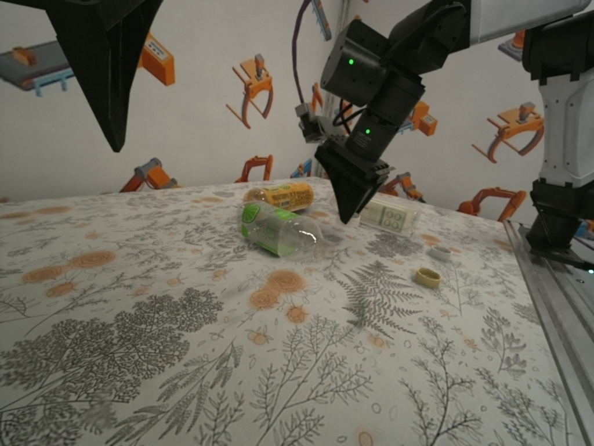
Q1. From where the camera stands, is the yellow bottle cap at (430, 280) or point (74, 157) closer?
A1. The yellow bottle cap at (430, 280) is nearer the lens.

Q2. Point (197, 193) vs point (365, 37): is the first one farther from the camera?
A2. yep

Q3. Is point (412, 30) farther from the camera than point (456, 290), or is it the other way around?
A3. My answer is point (456, 290).

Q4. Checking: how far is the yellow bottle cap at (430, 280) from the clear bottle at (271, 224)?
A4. Roughly 223 mm in a straight line.

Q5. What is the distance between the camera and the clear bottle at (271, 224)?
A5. Close to 319 mm.

